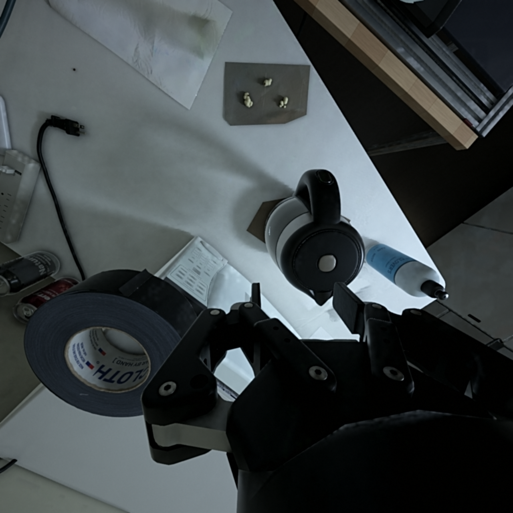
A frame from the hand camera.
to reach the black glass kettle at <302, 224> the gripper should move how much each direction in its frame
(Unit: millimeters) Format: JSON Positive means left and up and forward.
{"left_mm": -39, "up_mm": 33, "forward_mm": 159}
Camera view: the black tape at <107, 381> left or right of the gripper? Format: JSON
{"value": "left"}
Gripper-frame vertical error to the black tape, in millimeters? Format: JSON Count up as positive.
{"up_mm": -113}
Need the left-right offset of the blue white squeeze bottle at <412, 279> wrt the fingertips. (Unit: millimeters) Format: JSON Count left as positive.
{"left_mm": -258}
